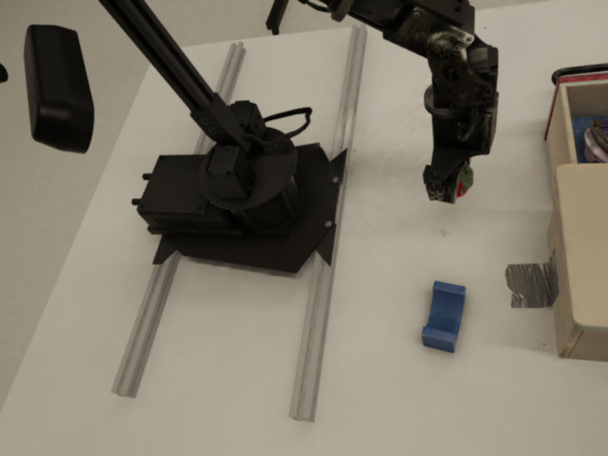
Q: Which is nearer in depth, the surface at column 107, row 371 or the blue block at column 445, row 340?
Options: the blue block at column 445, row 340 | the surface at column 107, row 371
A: the blue block at column 445, row 340
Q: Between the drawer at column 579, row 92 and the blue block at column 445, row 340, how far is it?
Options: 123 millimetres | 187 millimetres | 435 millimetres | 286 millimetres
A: 286 millimetres
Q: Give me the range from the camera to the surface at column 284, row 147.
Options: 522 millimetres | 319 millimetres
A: 522 millimetres
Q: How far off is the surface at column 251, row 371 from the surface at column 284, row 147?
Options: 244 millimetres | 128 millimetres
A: 244 millimetres
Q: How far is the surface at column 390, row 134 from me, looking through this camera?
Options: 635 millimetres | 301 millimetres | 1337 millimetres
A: 635 millimetres
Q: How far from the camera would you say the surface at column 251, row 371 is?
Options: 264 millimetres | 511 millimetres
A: 511 millimetres
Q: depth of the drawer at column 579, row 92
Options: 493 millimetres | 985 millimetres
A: 493 millimetres
